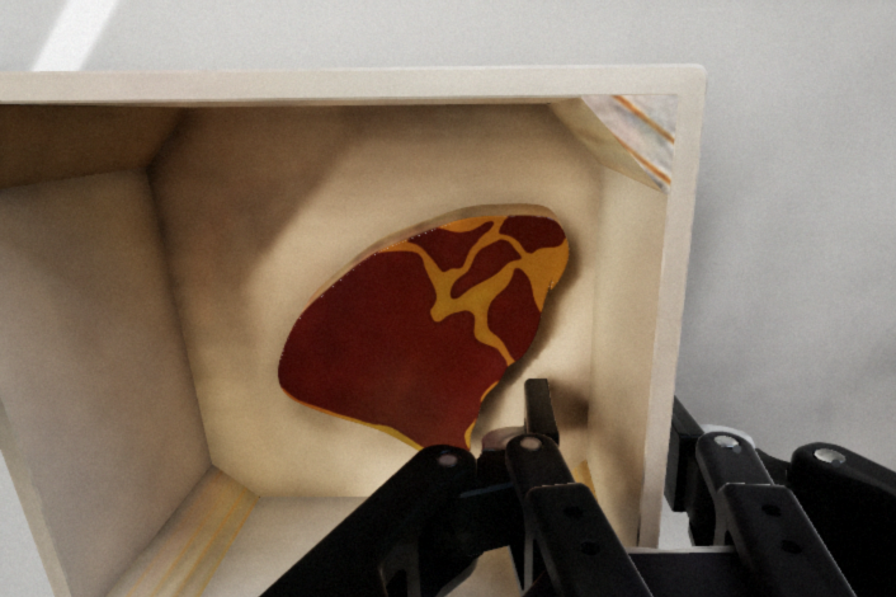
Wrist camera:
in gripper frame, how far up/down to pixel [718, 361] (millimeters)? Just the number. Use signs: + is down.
-13

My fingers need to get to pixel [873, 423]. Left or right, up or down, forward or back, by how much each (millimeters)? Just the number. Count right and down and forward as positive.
+94, +9, +7

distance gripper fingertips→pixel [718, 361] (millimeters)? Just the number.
43

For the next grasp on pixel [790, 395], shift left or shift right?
right

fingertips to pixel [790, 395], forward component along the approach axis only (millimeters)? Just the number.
6

